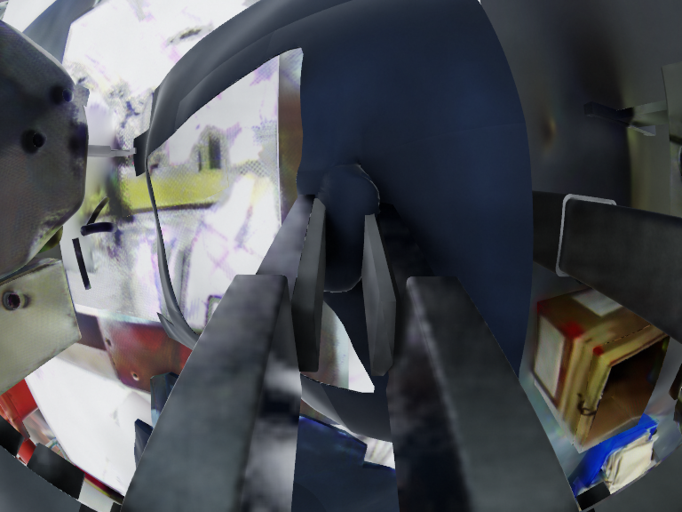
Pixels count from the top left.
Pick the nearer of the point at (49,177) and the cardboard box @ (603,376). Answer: the point at (49,177)
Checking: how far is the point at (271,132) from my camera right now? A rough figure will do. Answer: ~9 inches
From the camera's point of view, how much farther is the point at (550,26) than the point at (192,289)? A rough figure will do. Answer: ~24 inches
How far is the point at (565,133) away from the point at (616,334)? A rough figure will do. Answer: ~35 inches
